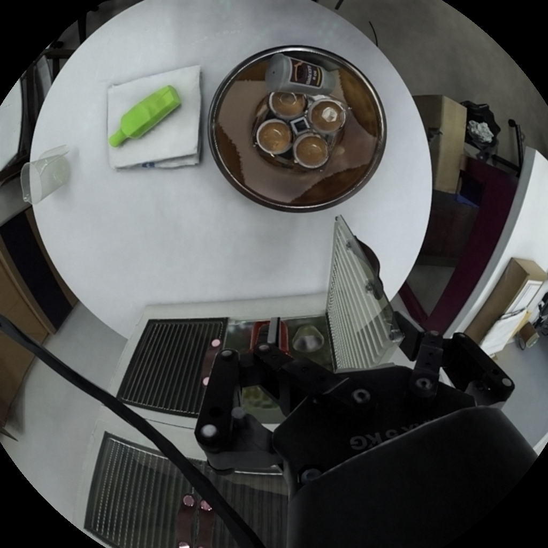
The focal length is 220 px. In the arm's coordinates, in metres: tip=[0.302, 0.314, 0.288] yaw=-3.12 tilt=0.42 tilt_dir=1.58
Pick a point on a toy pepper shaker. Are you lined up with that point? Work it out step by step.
Toy pepper shaker: pixel (298, 74)
Spot straight below the gripper: (306, 212)
Error right in the picture: about -0.019 m
Error up in the picture: about 0.187 m
Picture right, in the arm's axes = (cos(yaw), sin(yaw)) = (cos(-3.12), sin(-3.12)) = (-1.000, -0.022)
Picture up, in the arm's axes = (-sin(yaw), cos(yaw)) = (0.022, -1.000)
Move = error right * picture right + error up * picture up = -0.019 * (-1.000, -0.022) + 0.187 * (0.022, -1.000) = (0.023, -0.187) m
Target = tip + move = (0.302, 0.314) + (0.023, -0.187) = (0.325, 0.127) m
Distance to move = sqrt(0.023^2 + (-0.187)^2) = 0.188 m
Lined up (within 0.02 m)? 0.188 >= 0.02, so no
